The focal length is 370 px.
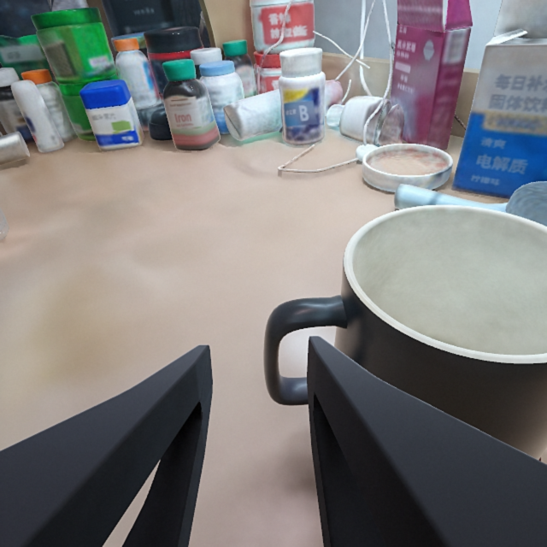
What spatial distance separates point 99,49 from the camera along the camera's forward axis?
1.837ft

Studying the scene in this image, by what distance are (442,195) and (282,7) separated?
1.368ft

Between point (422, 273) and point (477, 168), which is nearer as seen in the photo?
point (422, 273)

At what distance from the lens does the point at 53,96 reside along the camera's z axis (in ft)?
1.959

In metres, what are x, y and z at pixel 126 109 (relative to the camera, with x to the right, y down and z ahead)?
(-0.217, -0.243, 0.546)

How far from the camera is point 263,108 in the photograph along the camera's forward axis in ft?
1.742

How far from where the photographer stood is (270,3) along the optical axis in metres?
0.550

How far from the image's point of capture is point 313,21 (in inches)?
23.20

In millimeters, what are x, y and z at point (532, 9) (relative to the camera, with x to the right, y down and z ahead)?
(206, -209, 293)

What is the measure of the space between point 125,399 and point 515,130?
15.07 inches

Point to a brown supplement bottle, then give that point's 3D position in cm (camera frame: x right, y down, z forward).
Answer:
(202, 132), at (-10.1, -20.1, 52.2)

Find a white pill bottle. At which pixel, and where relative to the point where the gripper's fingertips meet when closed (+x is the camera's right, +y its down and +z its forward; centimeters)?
(299, 90), offset (3.7, -25.8, 37.5)

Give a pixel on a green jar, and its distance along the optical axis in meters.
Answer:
(76, 31), 0.528 meters

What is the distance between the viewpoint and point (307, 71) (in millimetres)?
463

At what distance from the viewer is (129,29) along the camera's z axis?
713mm

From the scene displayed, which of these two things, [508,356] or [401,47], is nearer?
[508,356]

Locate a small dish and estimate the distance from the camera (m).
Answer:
[411,162], 0.420 m

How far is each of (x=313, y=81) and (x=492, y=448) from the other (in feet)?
1.656

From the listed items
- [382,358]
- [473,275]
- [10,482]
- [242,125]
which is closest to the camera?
[10,482]

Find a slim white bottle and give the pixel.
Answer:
[32, 119]

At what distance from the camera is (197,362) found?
0.259ft
